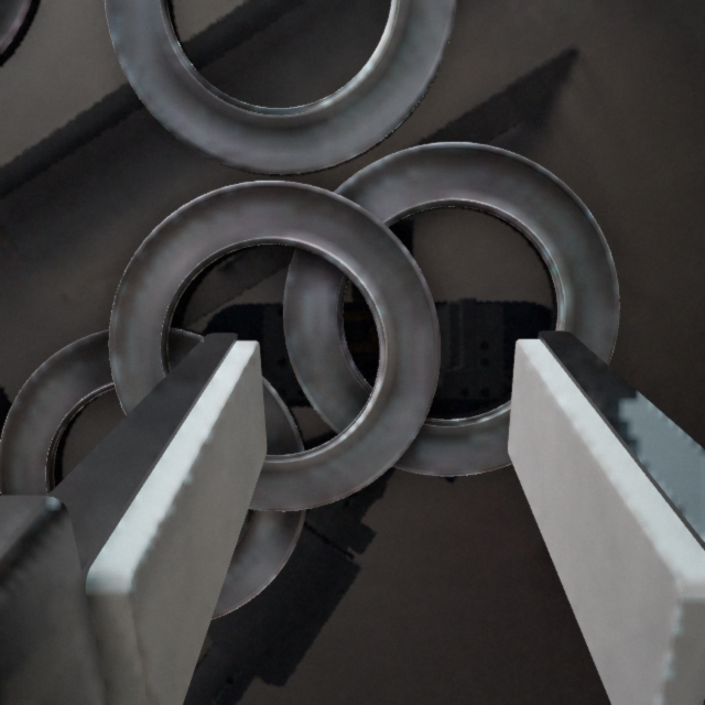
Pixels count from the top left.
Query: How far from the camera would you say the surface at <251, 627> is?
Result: 13.6 cm
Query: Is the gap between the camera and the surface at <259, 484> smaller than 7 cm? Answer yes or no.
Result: no
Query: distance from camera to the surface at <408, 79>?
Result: 11.7 cm
